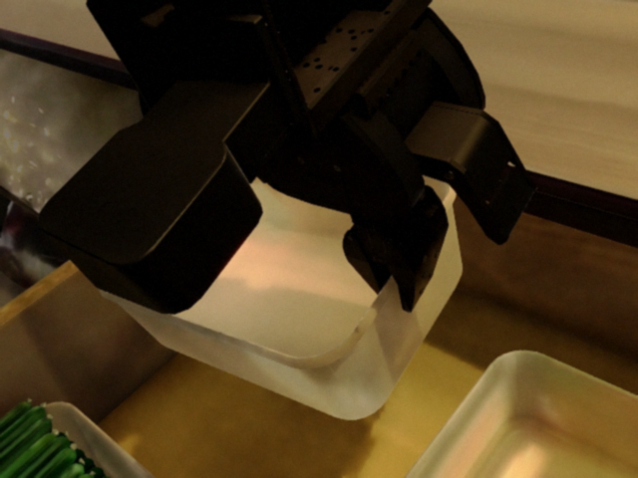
deeper of point (240, 293) and point (26, 226): point (26, 226)
point (224, 304) depth (from camera) (metres): 0.485
point (148, 1) distance from lens (metres): 0.234
point (187, 92) range from camera (metres): 0.202
point (493, 175) camera depth (metres): 0.253
point (410, 393) camera distance (metres): 0.520
distance point (148, 1) to point (26, 226) (metres): 1.519
